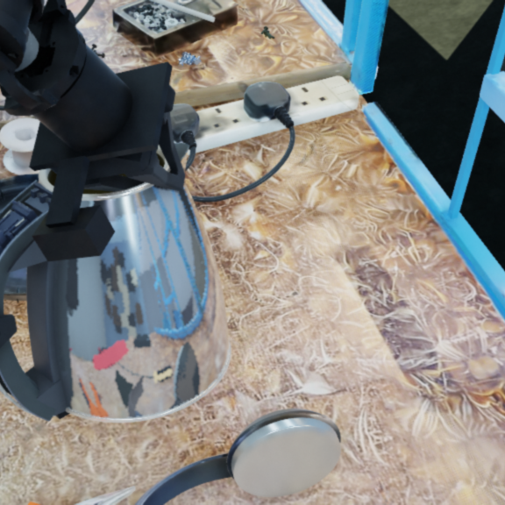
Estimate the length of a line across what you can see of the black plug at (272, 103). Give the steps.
Physical span ≈ 5.3 cm
Opposite edges: (243, 97), (290, 107)
Span in pixels = √((290 - 243)² + (107 - 97)²) = 48 px
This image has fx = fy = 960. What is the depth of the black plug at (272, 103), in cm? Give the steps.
Distance from the camera = focal length · physical span / span in pixels = 960 · 5.3 / 48 = 106.0 cm
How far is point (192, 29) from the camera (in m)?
1.215
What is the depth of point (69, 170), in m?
0.623
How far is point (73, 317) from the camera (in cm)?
72.0
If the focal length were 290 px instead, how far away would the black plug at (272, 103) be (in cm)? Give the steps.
Distance from the camera = focal length · physical span / span in pixels = 290 · 5.3 / 48 = 32.0 cm
